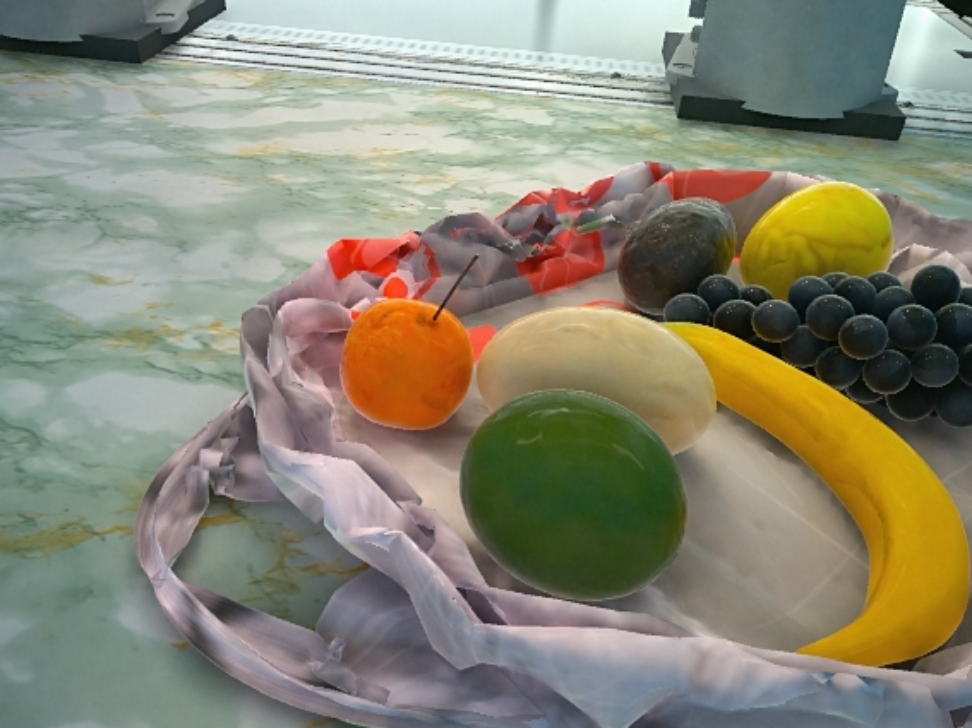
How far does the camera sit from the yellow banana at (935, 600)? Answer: 0.261 m
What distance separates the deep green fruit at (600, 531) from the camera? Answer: 0.255 m
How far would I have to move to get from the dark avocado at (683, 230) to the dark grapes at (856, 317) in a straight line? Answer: 0.090 m
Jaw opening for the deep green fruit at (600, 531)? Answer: 0.072 m
